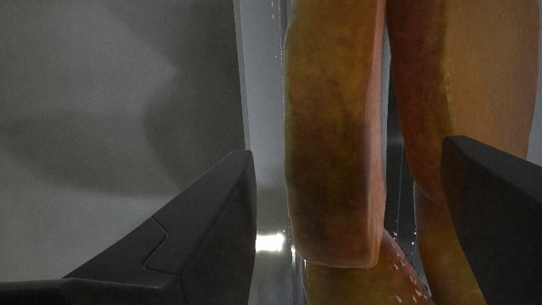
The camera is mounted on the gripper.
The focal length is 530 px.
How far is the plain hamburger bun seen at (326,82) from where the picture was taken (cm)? 10.4
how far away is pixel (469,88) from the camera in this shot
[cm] 15.1
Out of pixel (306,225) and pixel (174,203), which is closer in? pixel (174,203)
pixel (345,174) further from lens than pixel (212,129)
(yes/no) No.
